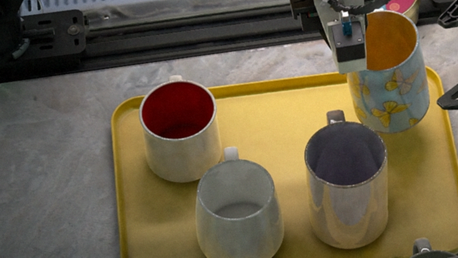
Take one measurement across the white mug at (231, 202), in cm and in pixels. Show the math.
Physical span ≈ 8.8 cm
Endpoints: (196, 202), (279, 202)
Apparent span = 279 − 196 = 83 px
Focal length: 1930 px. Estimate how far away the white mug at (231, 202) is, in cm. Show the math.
Distance = focal length × physical span ÷ apparent span = 1930 × 8.8 ÷ 83 = 204.6 cm
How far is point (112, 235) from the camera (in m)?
2.091
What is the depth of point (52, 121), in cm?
219.5
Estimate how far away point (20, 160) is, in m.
2.159
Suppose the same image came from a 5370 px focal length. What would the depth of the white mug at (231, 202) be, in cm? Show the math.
Distance = focal length × physical span ÷ apparent span = 5370 × 8.8 ÷ 83 = 569.3 cm
